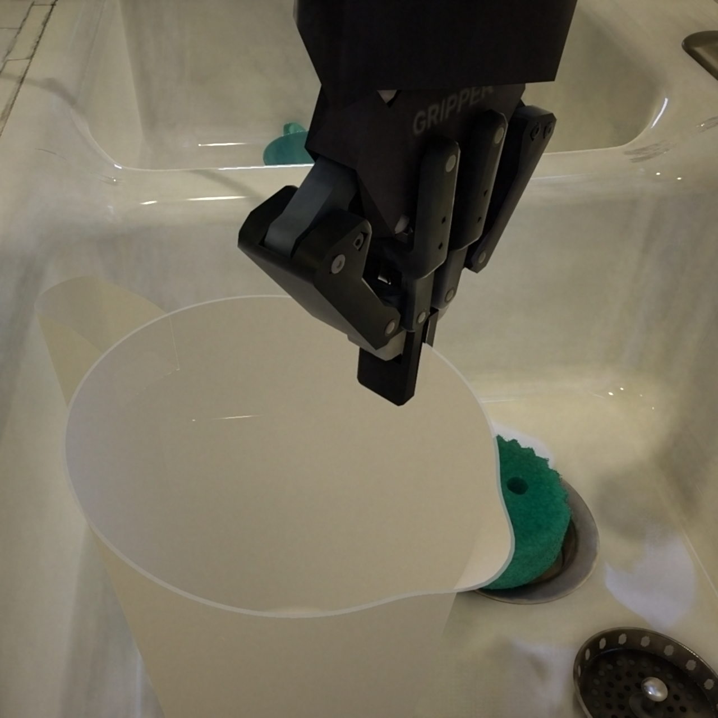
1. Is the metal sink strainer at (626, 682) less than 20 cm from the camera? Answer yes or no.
no
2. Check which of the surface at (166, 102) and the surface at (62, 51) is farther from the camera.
the surface at (166, 102)
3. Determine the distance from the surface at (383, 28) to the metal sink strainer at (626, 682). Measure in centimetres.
roughly 38.2 cm
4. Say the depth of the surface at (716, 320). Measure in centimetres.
roughly 51.8 cm
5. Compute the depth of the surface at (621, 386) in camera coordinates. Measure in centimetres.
roughly 60.3 cm
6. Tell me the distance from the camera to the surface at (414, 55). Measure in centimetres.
roughly 18.1 cm
